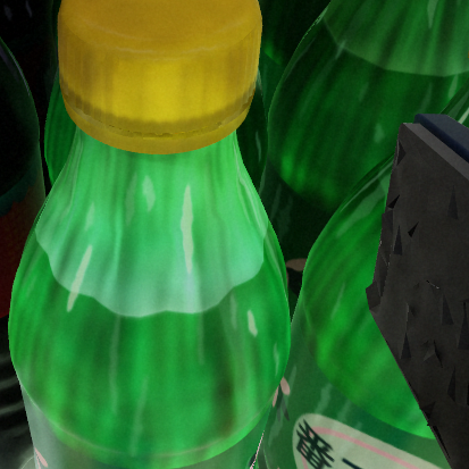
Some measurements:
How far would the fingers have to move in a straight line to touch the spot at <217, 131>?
18mm
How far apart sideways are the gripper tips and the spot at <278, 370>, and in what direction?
24mm right
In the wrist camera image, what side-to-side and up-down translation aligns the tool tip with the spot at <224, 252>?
10mm right / 16mm down
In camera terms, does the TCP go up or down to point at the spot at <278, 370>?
down
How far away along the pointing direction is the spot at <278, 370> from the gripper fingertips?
36mm
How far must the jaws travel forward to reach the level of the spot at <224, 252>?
24mm
